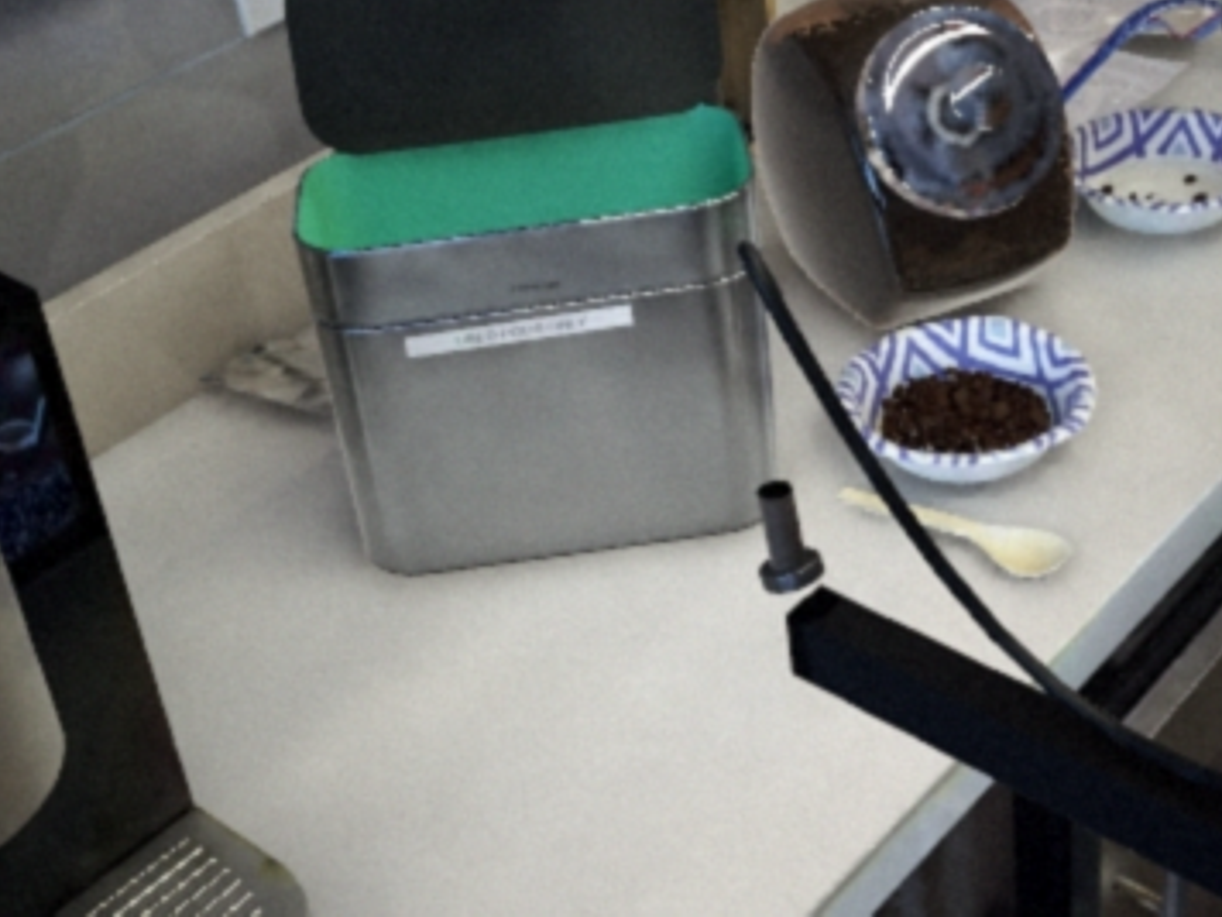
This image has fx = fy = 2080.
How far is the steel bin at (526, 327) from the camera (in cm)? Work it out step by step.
Actual span ≈ 24.0 cm
Opposite edges: (298, 265), (758, 202)
Span in pixels = sqrt((758 - 298)^2 + (265 - 202)^2) = 464 px
Depth = focal length * actual span / span in pixels = 2080 * 24.0 / 464 = 107.6 cm
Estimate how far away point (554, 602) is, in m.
1.147
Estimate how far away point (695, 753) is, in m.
1.037
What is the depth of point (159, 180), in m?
1.314
